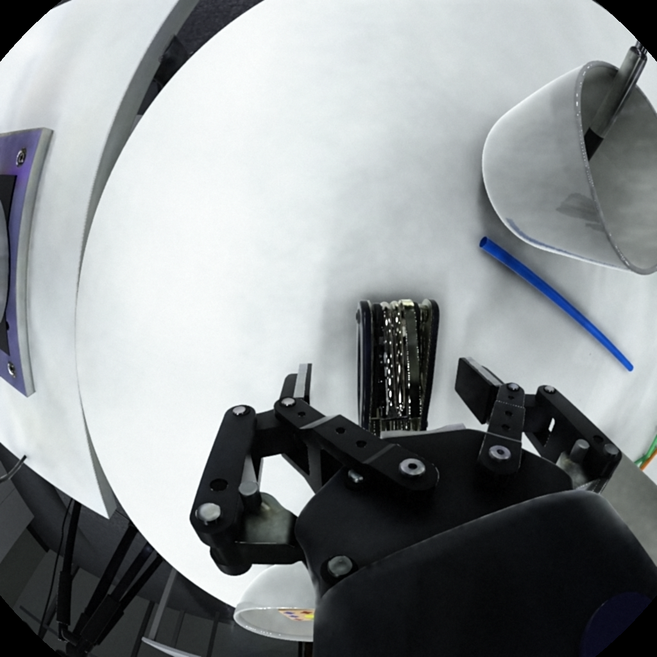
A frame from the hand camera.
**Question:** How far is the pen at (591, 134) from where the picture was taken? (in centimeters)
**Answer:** Roughly 7 cm

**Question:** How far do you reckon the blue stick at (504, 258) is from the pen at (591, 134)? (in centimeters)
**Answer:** Roughly 9 cm

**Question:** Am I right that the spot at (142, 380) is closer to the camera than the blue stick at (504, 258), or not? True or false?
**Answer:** False

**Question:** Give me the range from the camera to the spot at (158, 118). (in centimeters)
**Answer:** Roughly 13 cm

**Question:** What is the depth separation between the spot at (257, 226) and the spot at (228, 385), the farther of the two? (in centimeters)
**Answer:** Roughly 3 cm

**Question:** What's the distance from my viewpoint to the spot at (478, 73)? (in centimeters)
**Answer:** Roughly 12 cm

